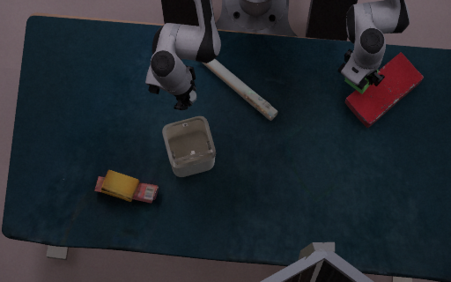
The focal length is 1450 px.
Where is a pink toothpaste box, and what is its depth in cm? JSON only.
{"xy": [144, 192], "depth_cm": 441.6}
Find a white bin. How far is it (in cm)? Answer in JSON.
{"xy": [195, 137], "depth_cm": 449.6}
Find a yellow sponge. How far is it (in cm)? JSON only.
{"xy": [115, 182], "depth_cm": 439.0}
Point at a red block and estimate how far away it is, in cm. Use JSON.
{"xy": [395, 78], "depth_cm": 448.9}
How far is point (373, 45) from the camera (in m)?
4.100
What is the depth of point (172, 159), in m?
4.314
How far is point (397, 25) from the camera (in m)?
4.155
